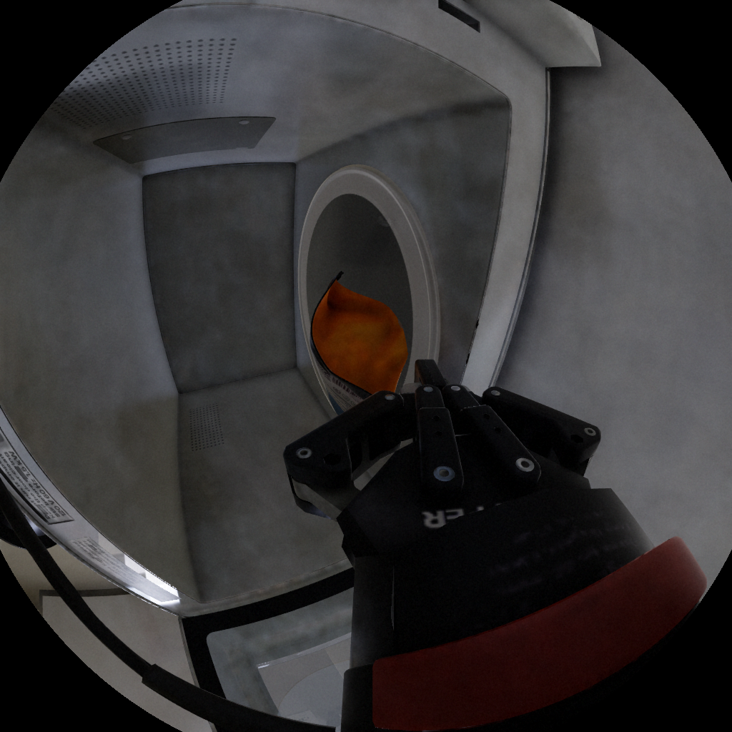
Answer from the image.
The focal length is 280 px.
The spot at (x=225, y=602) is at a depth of 17 cm.
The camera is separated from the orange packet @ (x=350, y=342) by 20 cm.
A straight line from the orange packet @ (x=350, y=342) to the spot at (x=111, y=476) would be 19 cm long.
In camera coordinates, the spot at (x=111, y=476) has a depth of 11 cm.
